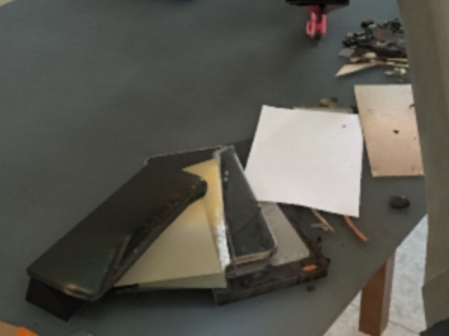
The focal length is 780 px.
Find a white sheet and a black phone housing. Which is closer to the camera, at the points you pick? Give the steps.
White sheet: pixel (334, 143), depth ≈ 65.4 cm
Black phone housing: pixel (162, 195), depth ≈ 55.0 cm
Compare the depths: 55.0 < 65.4
Answer: black phone housing
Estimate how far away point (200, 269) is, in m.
0.495
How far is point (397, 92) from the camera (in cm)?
72.6
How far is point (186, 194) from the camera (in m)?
0.552
